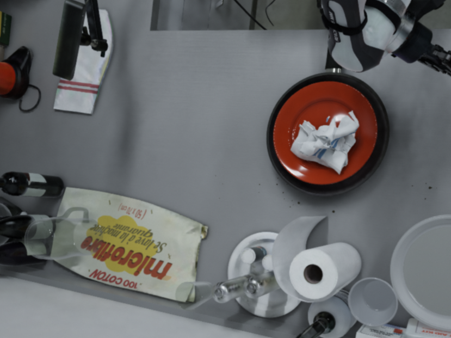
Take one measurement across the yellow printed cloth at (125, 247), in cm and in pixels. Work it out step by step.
Actual span ≈ 27.2 cm
Opposite edges: (117, 286), (137, 199)
Span in the image = √((137 - 117)² + (286 - 199)²) = 89 px
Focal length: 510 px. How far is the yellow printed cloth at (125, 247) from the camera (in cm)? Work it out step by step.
Distance from the camera = focal length × actual span / span in the image = 510 × 27.2 / 89 = 155.9 cm
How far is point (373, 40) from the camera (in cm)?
88.3
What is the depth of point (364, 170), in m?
1.301
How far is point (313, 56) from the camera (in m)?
1.365
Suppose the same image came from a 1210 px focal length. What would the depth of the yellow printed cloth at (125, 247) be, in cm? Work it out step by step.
Distance from the camera = focal length × actual span / span in the image = 1210 × 27.2 / 89 = 369.8 cm
